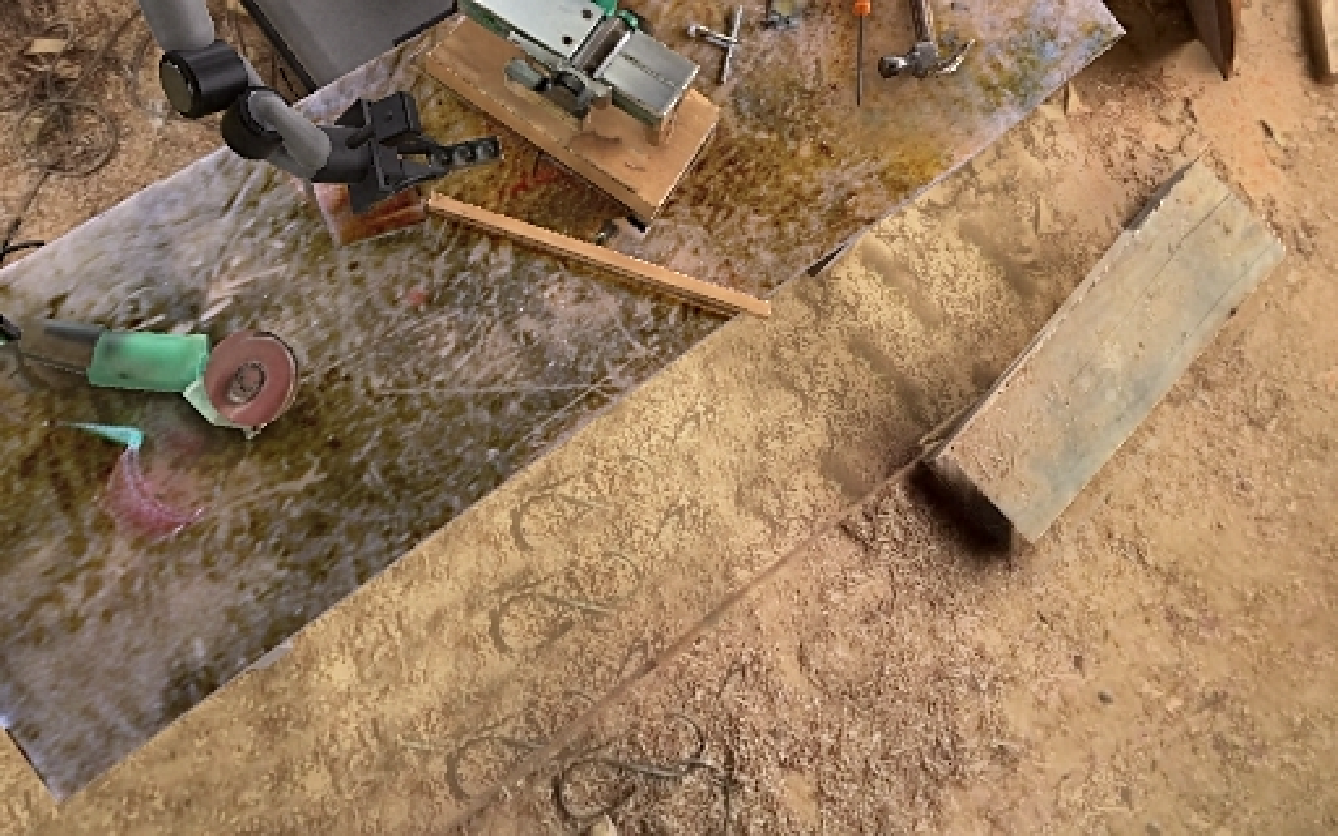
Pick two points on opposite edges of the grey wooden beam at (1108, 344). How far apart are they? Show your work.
Actual size ≈ 26.0 cm
Edge pixels: (1062, 305), (1165, 394)
Apparent size = √((1165 − 1062)² + (394 − 305)²) = 136 px
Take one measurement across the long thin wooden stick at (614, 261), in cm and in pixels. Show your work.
Actual size ≈ 41.9 cm
Edge pixels: (428, 200), (770, 312)
Apparent size = √((770 − 428)² + (312 − 200)²) = 360 px
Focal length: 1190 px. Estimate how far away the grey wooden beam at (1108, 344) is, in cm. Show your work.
Distance from the camera = focal length × actual size ÷ apparent size = 1190 × 26.0 ÷ 136 = 227.5 cm
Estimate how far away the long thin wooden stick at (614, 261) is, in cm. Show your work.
Distance from the camera = focal length × actual size ÷ apparent size = 1190 × 41.9 ÷ 360 = 138.5 cm
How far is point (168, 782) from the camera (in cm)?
190.9
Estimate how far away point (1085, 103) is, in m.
2.509
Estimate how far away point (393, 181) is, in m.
1.201
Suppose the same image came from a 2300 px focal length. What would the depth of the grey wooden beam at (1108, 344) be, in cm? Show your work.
Distance from the camera = focal length × actual size ÷ apparent size = 2300 × 26.0 ÷ 136 = 439.7 cm
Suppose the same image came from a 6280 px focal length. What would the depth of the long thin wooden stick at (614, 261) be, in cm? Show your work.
Distance from the camera = focal length × actual size ÷ apparent size = 6280 × 41.9 ÷ 360 = 730.9 cm
